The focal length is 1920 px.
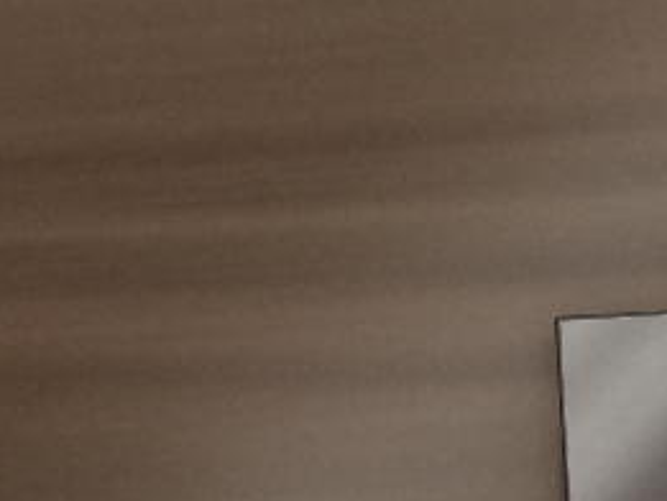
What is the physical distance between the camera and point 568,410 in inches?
7.32

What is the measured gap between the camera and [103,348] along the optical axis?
0.195 m

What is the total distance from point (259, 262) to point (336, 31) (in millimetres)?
27

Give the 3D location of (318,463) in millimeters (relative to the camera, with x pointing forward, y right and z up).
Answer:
(188, -2, -21)

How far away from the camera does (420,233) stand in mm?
196

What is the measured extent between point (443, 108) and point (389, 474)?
4.0 cm

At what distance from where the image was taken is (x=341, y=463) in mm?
188

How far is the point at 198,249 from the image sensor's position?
19.8 cm

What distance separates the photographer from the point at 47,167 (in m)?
0.203

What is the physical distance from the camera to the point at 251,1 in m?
0.208

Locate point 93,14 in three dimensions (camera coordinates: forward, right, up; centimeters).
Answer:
(20.9, -2.6, 2.6)

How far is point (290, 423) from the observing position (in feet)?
0.624

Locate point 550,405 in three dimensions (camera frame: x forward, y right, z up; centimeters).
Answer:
(18.8, 2.1, -1.5)

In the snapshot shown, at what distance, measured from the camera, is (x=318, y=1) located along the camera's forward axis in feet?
0.680
